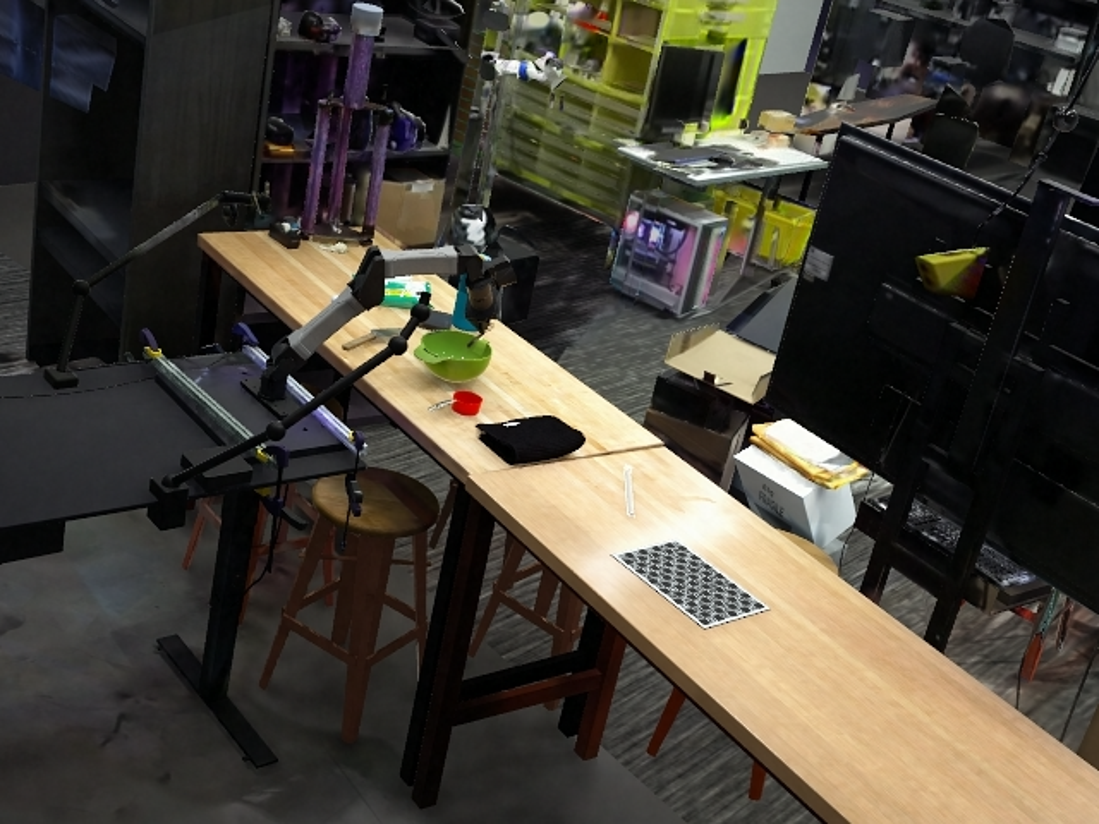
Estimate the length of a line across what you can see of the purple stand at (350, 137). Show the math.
True span ≈ 70.9 cm
Opposite edges: (336, 238), (370, 5)
Span in pixels = sqrt((370 - 336)^2 + (238 - 5)^2) = 235 px
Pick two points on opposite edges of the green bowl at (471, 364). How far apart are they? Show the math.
True span ≈ 18.1 cm
Opposite edges: (420, 344), (487, 367)
Span in pixels = sqrt((487 - 420)^2 + (367 - 344)^2) = 71 px
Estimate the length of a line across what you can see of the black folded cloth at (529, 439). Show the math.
True span ≈ 23.6 cm
Opposite edges: (486, 446), (581, 432)
Span in pixels = sqrt((581 - 486)^2 + (446 - 432)^2) = 96 px
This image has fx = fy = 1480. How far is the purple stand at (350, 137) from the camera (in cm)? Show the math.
Distance from the camera = focal length * true span / span in pixels = 1480 * 70.9 / 235 = 446.5 cm
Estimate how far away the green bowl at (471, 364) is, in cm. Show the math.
Distance from the camera = focal length * true span / span in pixels = 1480 * 18.1 / 71 = 377.3 cm
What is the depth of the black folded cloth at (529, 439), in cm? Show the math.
Distance from the camera = focal length * true span / span in pixels = 1480 * 23.6 / 96 = 363.8 cm
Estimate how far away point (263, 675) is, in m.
4.050
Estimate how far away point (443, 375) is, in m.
3.784
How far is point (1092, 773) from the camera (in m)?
2.805
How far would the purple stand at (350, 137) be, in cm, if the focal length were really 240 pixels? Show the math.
Distance from the camera = focal length * true span / span in pixels = 240 * 70.9 / 235 = 72.4 cm
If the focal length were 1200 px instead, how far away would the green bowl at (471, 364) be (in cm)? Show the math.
Distance from the camera = focal length * true span / span in pixels = 1200 * 18.1 / 71 = 305.9 cm
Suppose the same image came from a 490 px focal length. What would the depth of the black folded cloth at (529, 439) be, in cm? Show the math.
Distance from the camera = focal length * true span / span in pixels = 490 * 23.6 / 96 = 120.5 cm
